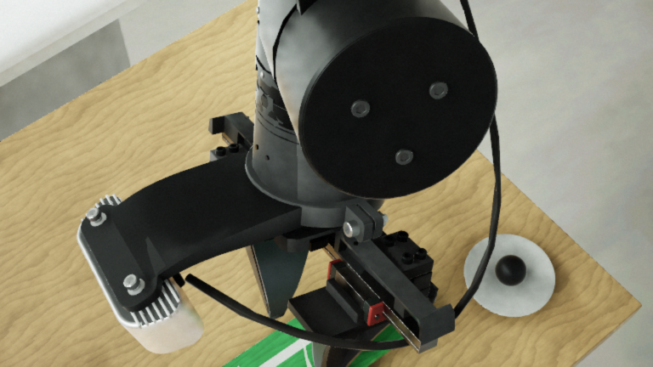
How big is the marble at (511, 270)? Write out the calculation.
Physical size ≈ 1.8 cm
Edges: (511, 254), (511, 286)
Apparent size = 286 − 254 = 32 px
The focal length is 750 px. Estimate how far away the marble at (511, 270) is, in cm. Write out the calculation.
Distance = focal length × physical size / apparent size = 750 × 1.8 / 32 = 42.2 cm
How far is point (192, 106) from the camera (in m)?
0.512
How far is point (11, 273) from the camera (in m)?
0.454
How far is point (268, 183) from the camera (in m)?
0.312
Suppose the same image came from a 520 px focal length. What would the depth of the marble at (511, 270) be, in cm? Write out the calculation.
Distance = focal length × physical size / apparent size = 520 × 1.8 / 32 = 29.2 cm
